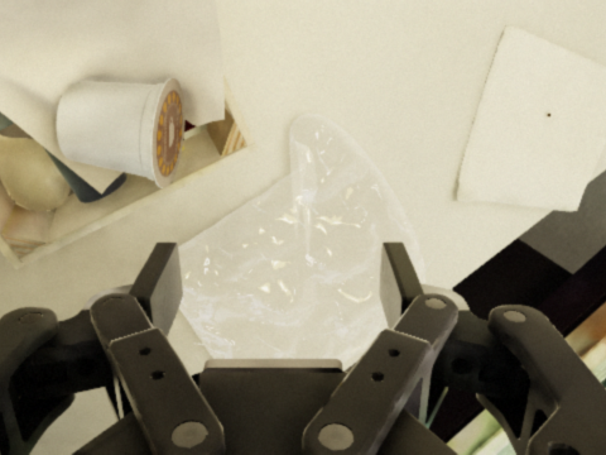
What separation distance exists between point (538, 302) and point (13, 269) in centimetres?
51.9

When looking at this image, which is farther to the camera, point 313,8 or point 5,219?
point 313,8

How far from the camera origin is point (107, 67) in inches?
9.77

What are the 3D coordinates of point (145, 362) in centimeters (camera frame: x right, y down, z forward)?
(-3.2, 2.8, 11.2)

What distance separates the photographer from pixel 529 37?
36.1 cm

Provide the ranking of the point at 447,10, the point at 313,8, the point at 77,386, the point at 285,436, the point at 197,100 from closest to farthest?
the point at 285,436 < the point at 77,386 < the point at 197,100 < the point at 313,8 < the point at 447,10

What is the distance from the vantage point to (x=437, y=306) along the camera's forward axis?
0.456 feet

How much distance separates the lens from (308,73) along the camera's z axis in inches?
12.93

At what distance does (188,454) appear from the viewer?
0.09m

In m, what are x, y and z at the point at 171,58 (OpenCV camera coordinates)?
(-0.060, -0.077, 0.246)

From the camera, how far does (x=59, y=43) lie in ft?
0.75

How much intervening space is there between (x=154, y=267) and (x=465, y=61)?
0.896 ft

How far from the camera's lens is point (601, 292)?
544 millimetres

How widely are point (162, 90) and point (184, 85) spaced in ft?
0.08

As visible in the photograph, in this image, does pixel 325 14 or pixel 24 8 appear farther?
pixel 325 14

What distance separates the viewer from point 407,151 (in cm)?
37.1

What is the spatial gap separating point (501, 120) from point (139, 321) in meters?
0.32
